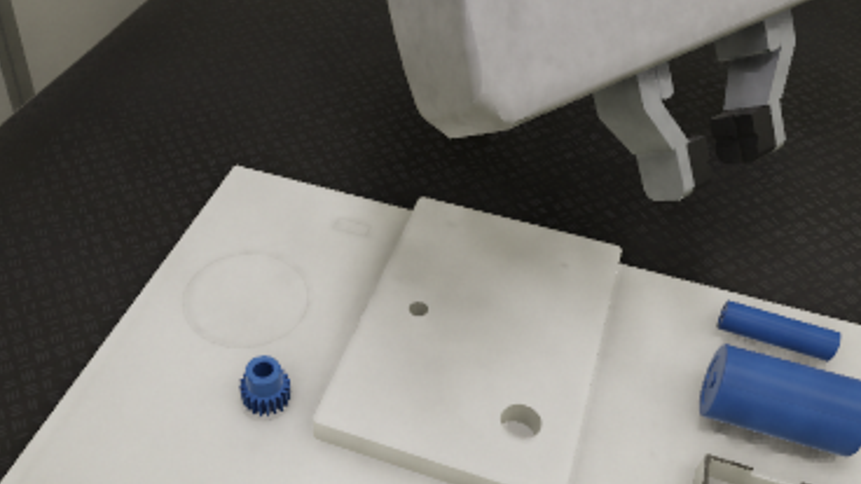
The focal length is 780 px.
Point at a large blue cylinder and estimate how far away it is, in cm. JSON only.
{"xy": [752, 403], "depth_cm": 31.8}
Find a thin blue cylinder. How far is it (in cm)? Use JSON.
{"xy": [740, 314], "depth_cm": 36.2}
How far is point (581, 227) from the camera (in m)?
0.43
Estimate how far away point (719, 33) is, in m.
0.25
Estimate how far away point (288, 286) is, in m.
0.39
